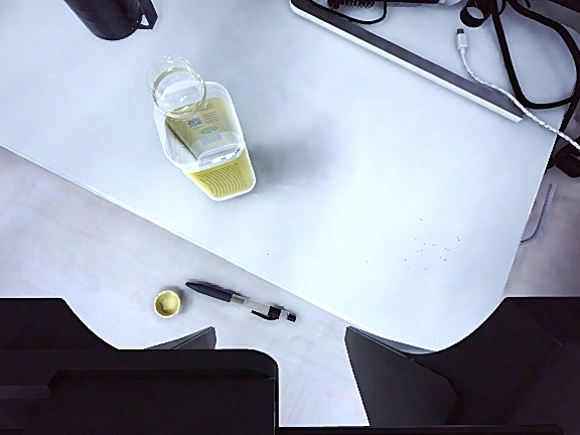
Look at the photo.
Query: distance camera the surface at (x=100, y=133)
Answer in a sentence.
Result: The surface at (x=100, y=133) lies at roughly 0.305 meters from the camera.
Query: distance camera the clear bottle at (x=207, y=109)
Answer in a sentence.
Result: The clear bottle at (x=207, y=109) lies at roughly 0.161 meters from the camera.
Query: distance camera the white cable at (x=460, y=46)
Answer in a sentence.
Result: The white cable at (x=460, y=46) lies at roughly 0.335 meters from the camera.
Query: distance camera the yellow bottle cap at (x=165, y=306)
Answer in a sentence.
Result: The yellow bottle cap at (x=165, y=306) lies at roughly 0.327 meters from the camera.
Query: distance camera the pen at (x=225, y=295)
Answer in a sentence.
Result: The pen at (x=225, y=295) lies at roughly 0.324 meters from the camera.
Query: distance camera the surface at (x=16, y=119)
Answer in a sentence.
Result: The surface at (x=16, y=119) lies at roughly 0.303 meters from the camera.
